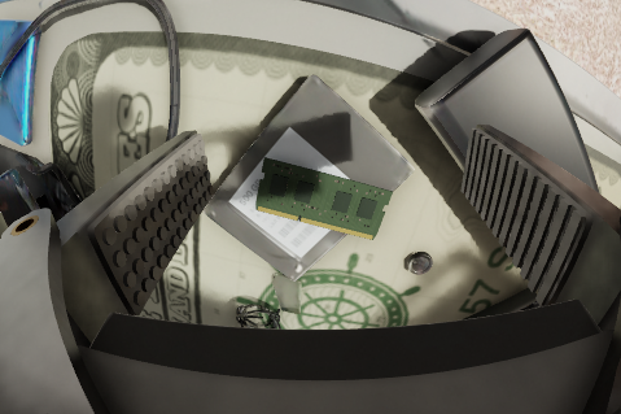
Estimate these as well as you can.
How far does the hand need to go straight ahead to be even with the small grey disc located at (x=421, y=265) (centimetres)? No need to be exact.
4 centimeters or so.

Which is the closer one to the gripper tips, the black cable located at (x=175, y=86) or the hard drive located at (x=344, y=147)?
The hard drive — that one's closer.

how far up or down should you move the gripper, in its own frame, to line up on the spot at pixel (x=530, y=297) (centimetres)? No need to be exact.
In the tool frame, the vertical correction needed to align with the spot at pixel (x=530, y=297) is 12 centimeters down.

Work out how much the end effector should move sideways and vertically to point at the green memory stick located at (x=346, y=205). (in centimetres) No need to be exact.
1 centimeter to the right and 4 centimeters down should do it.

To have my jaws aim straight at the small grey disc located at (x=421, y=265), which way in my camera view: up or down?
Down, as the camera sees it.

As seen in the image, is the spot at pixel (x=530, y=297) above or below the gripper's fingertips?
The spot at pixel (x=530, y=297) appears below the gripper's fingertips in the image.

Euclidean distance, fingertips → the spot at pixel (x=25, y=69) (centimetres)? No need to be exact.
roughly 23 centimeters

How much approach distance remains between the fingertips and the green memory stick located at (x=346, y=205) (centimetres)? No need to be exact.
The green memory stick located at (x=346, y=205) is 4 centimeters ahead.

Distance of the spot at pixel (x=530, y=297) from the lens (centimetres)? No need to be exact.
The spot at pixel (x=530, y=297) sits about 19 centimeters away.

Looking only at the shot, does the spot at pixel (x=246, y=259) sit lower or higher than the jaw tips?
In the shot, the spot at pixel (x=246, y=259) appears lower than the jaw tips.

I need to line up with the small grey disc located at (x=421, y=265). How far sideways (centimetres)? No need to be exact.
That's 5 centimeters to the right.

